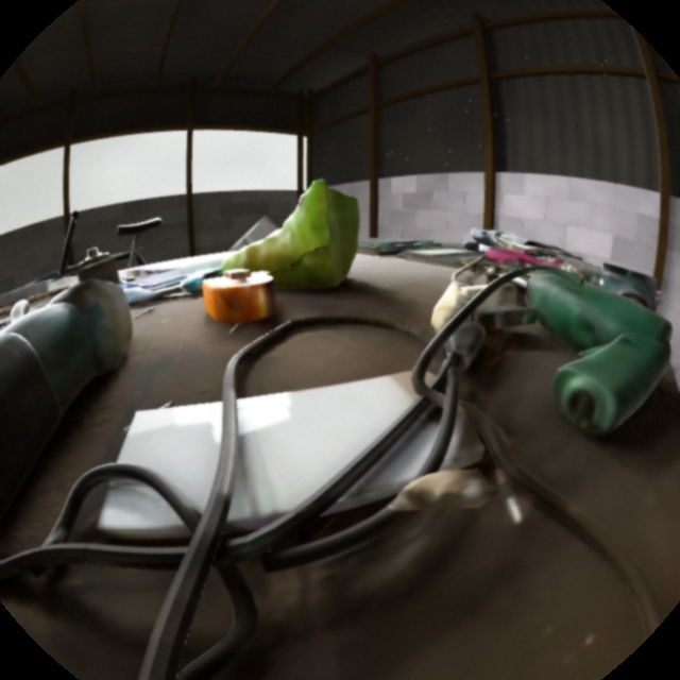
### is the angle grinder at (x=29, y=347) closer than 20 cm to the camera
yes

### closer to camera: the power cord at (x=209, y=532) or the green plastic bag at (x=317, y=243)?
the power cord

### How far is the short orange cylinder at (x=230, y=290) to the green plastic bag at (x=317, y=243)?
11.9 cm

